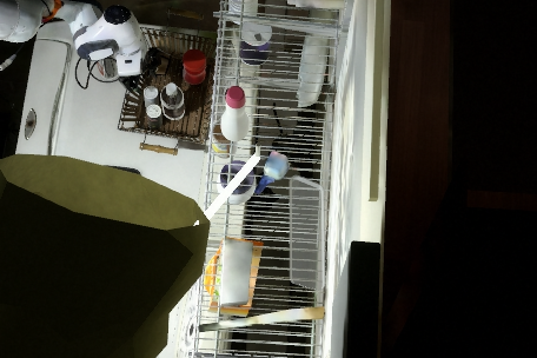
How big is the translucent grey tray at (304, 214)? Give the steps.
Physical size ≈ 26.7 cm
Edges: (306, 179), (308, 288)
Apparent size = √((308 - 306)² + (288 - 179)²) = 109 px
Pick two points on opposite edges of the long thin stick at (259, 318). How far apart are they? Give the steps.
Physical size ≈ 29.5 cm
Edges: (197, 326), (324, 311)
Apparent size = √((324 - 197)² + (326 - 311)²) = 128 px
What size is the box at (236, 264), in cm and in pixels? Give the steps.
Physical size ≈ 15.6 cm
Edges: (233, 305), (238, 240)
Apparent size = √((238 - 233)² + (305 - 240)²) = 65 px
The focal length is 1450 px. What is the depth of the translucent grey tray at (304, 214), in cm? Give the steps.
Distance = focal length · physical size / apparent size = 1450 · 26.7 / 109 = 355.2 cm
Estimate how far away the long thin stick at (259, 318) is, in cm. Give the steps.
Distance = focal length · physical size / apparent size = 1450 · 29.5 / 128 = 334.2 cm
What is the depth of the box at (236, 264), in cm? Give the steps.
Distance = focal length · physical size / apparent size = 1450 · 15.6 / 65 = 348.0 cm
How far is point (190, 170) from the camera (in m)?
4.20
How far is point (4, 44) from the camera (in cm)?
524.7
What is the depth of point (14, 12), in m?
3.66
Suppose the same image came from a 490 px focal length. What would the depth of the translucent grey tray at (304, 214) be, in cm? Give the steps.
Distance = focal length · physical size / apparent size = 490 · 26.7 / 109 = 120.0 cm
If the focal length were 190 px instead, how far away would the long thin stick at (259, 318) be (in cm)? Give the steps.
Distance = focal length · physical size / apparent size = 190 · 29.5 / 128 = 43.8 cm
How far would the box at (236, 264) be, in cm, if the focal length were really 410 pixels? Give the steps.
Distance = focal length · physical size / apparent size = 410 · 15.6 / 65 = 98.4 cm
